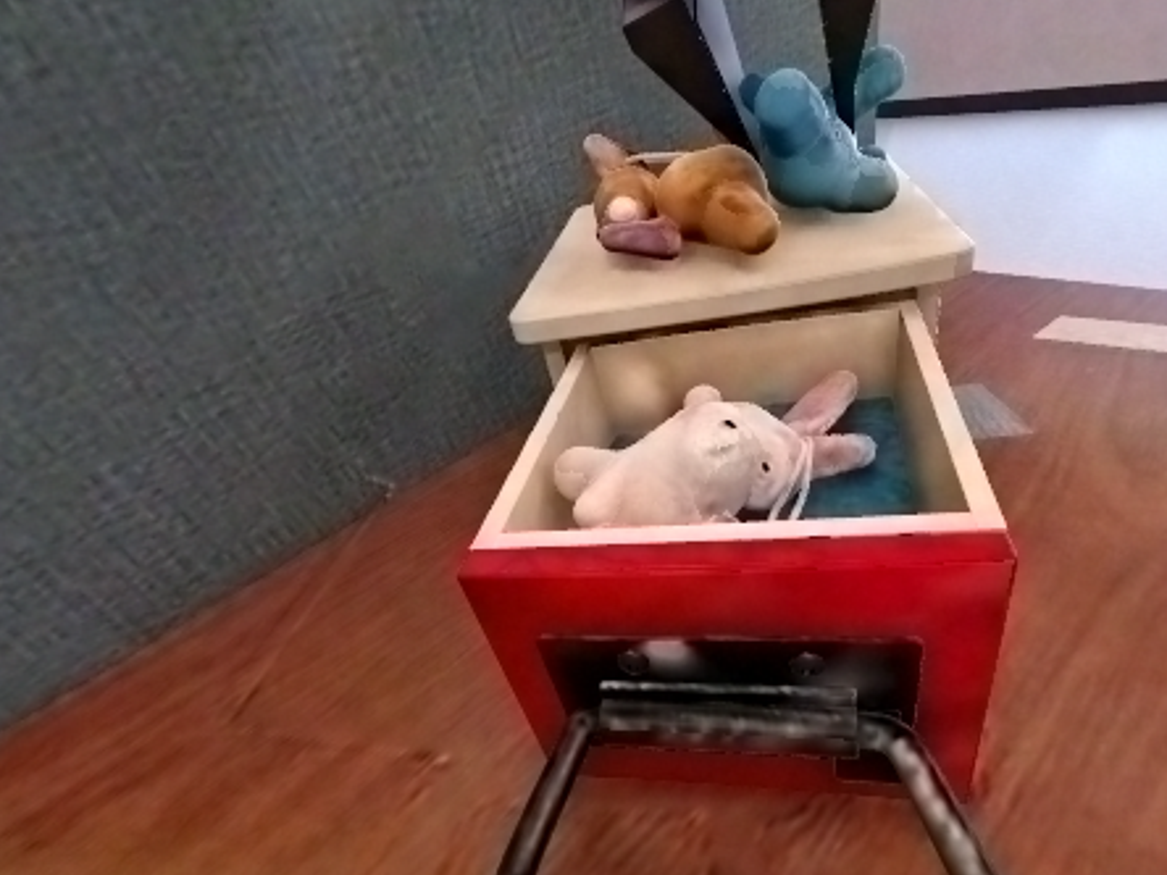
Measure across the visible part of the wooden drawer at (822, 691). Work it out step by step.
Actual size ~ 11.5 cm
Edges: (528, 721), (993, 674)
Apparent size = sqrt((993 - 528)**2 + (721 - 674)**2) = 467 px
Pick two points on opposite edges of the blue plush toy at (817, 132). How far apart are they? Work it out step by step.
Actual size ~ 5.0 cm
Edges: (799, 71), (841, 212)
Apparent size = sqrt((841 - 799)**2 + (212 - 71)**2) = 147 px
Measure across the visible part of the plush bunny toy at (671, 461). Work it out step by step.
Actual size ~ 9.1 cm
Edges: (554, 474), (872, 439)
Apparent size = sqrt((872 - 554)**2 + (474 - 439)**2) = 320 px
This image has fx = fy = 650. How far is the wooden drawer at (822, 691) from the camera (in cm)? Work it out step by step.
Distance = focal length * actual size / apparent size = 650 * 11.5 / 467 = 16.0 cm
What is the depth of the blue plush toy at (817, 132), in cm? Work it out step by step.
Distance = focal length * actual size / apparent size = 650 * 5.0 / 147 = 22.1 cm
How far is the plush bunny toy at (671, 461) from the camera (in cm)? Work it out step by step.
Distance = focal length * actual size / apparent size = 650 * 9.1 / 320 = 18.5 cm
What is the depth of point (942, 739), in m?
0.15
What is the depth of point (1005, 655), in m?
0.20
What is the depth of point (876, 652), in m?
0.14
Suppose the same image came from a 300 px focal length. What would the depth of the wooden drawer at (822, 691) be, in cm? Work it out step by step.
Distance = focal length * actual size / apparent size = 300 * 11.5 / 467 = 7.4 cm
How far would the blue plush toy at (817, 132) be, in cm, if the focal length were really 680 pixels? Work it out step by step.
Distance = focal length * actual size / apparent size = 680 * 5.0 / 147 = 23.1 cm
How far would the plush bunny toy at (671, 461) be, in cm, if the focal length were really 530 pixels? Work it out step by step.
Distance = focal length * actual size / apparent size = 530 * 9.1 / 320 = 15.1 cm
